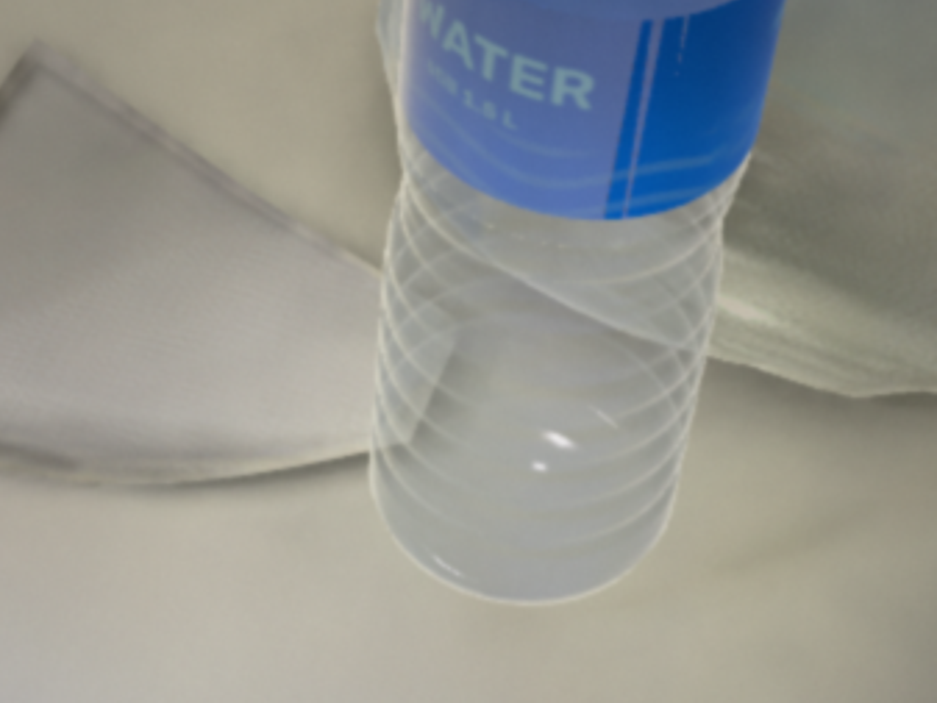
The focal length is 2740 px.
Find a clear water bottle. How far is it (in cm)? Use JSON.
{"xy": [543, 457], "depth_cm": 70.3}
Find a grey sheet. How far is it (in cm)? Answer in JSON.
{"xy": [76, 243], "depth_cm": 83.8}
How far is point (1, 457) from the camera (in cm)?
78.1
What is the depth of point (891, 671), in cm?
75.5
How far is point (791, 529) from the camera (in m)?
0.786
